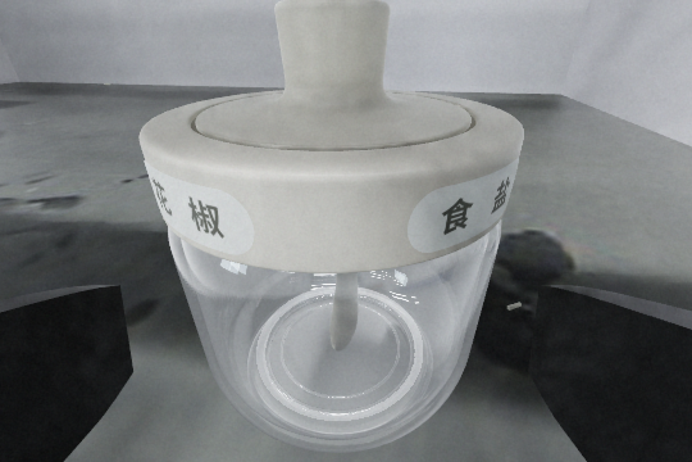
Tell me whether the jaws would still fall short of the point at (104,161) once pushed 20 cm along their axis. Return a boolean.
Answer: True
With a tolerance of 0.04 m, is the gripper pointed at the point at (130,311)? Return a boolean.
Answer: False
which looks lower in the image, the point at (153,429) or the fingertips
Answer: The point at (153,429)
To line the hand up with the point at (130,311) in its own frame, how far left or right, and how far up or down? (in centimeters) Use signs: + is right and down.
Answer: -8.5, 2.5
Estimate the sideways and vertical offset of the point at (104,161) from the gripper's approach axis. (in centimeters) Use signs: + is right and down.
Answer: -21.5, -3.4
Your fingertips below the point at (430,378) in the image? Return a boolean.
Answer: False
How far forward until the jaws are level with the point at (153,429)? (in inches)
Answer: 0.6
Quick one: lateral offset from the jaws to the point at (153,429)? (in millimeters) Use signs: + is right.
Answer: -52
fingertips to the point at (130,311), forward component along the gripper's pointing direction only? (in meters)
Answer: 0.061
